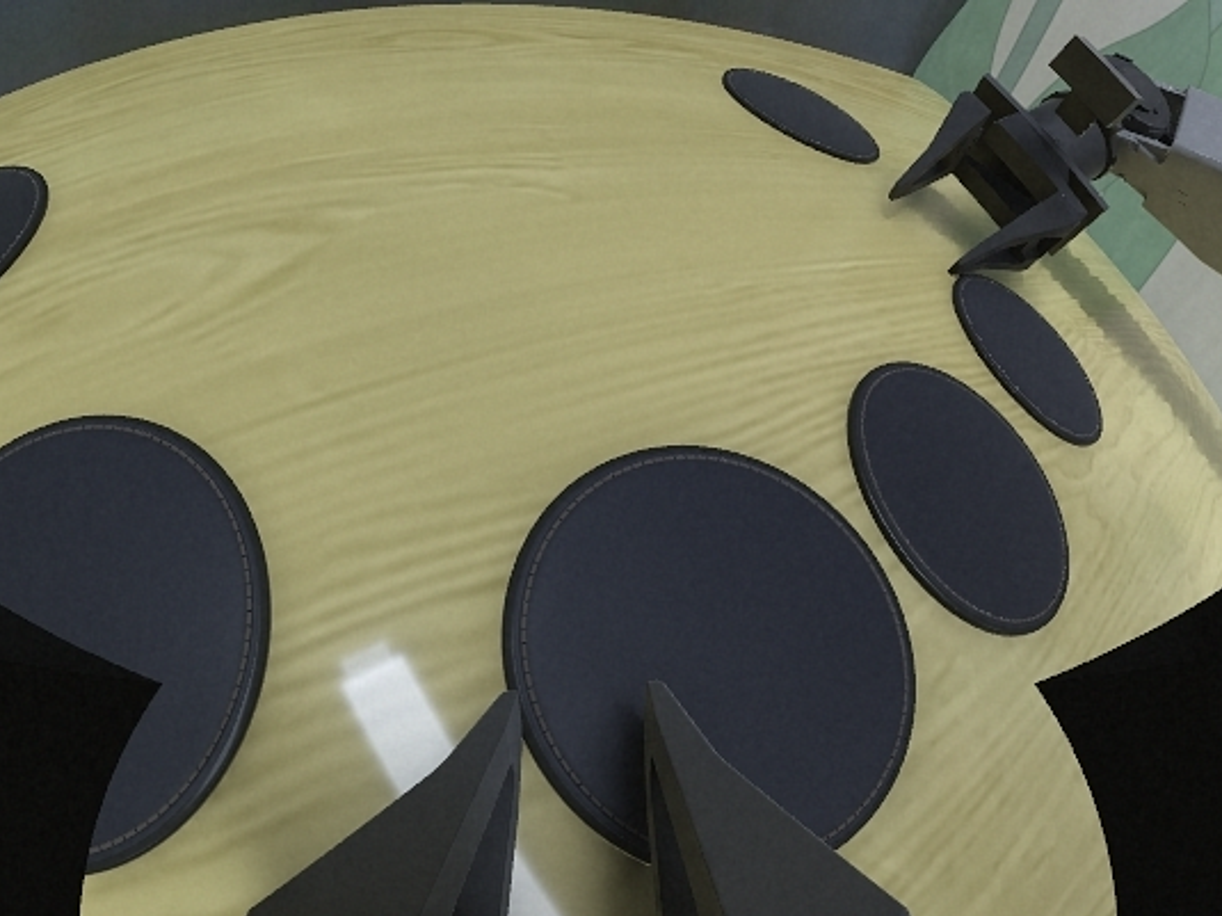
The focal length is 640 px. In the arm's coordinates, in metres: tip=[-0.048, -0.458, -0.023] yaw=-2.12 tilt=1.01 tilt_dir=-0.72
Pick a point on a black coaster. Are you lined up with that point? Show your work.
Black coaster: at (981, 311)
Going straight down, the gripper lands at: (575, 714)
Gap right in the picture ≈ 0.205 m
Gap up in the picture ≈ 0.199 m
Picture right, in the arm's axes = (cos(yaw), sin(yaw)) = (cos(-2.12), sin(-2.12)) = (-0.522, -0.853)
Picture up, in the arm's axes = (-sin(yaw), cos(yaw)) = (0.853, -0.522)
Move = gap right × picture right + gap up × picture up = 0.205 × (-0.522, -0.853) + 0.199 × (0.853, -0.522) = (0.063, -0.279) m
Target = tip + move = (-0.048, -0.458) + (0.063, -0.279) = (0.015, -0.737) m
Distance to move = √(0.063² + (-0.279)²) = 0.286 m
Lined up (within 0.02 m)? 0.286 ≥ 0.02, so no
